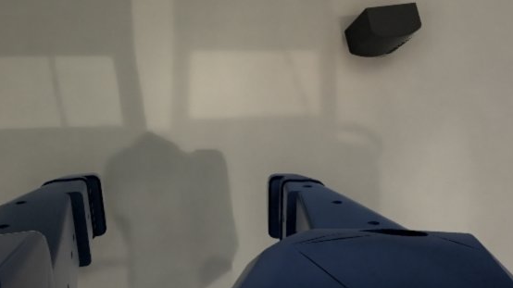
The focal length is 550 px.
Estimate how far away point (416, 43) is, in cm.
17.4
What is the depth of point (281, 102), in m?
0.16
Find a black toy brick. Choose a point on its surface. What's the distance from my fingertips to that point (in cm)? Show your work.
Where the fingertips would meet: pixel (198, 189), depth ≈ 11.1 cm
Black toy brick: pixel (374, 24), depth ≈ 15.4 cm
Forward = object depth - fingertip depth = 15.4 - 11.1 = 4.3 cm
Right of the fingertips ≈ 4.7 cm
Down from the fingertips ≈ -4.4 cm
Straight-line distance = sqrt(forward^2 + right^2 + down^2) = sqrt(4.3^2 + 4.7^2 + (-4.4)^2) = 7.7 cm
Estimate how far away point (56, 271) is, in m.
0.07
